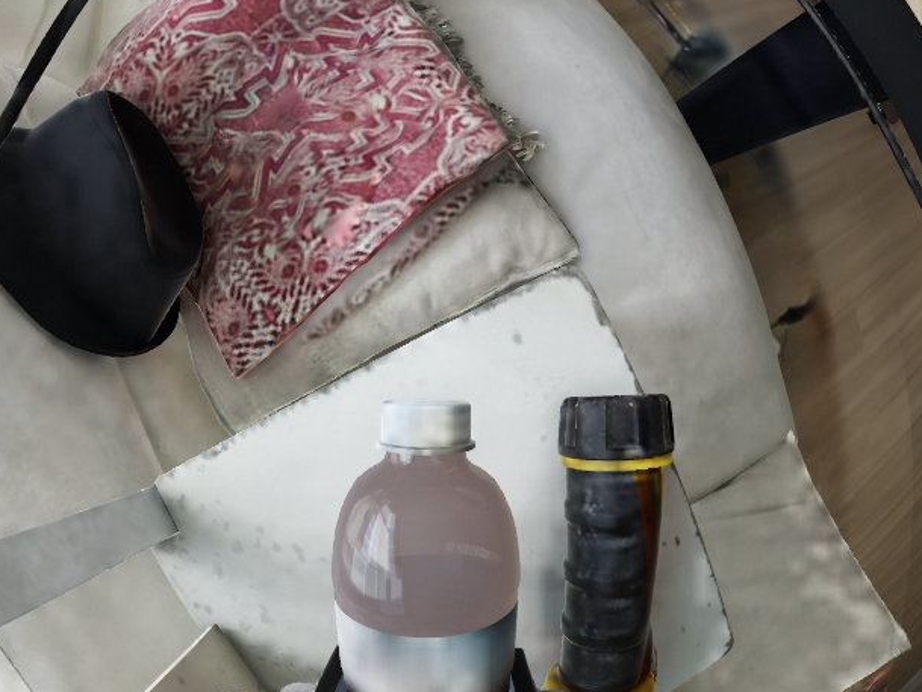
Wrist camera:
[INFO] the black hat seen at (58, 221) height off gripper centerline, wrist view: up 23 centimetres
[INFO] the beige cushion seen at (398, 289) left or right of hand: left
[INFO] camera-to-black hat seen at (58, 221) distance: 25 centimetres
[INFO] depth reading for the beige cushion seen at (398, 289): 39 centimetres
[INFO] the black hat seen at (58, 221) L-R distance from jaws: left 30 centimetres
